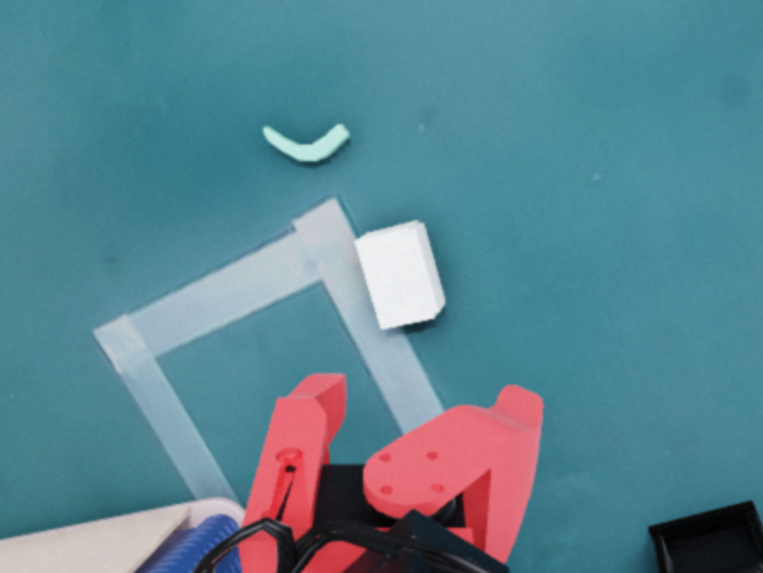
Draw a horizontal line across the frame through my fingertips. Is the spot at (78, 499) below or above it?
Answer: below
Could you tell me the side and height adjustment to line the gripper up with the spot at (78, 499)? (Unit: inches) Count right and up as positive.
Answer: (-5.8, -4.9)
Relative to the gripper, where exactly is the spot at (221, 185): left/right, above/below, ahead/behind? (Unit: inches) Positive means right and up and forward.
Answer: (-2.6, 0.8, 3.9)
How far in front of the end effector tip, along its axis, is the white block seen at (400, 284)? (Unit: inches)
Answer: 2.5
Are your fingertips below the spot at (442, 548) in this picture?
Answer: no
